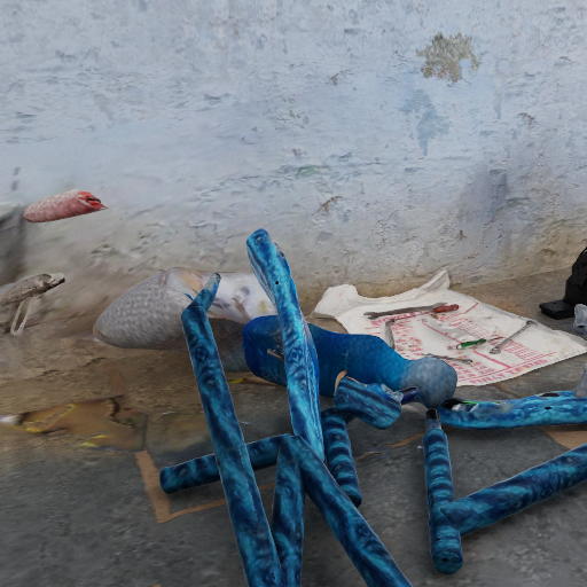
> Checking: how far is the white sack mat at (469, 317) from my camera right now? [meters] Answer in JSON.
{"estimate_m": 1.86}
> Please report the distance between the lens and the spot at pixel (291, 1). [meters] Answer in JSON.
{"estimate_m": 1.62}
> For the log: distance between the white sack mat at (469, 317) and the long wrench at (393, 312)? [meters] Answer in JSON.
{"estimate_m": 0.21}
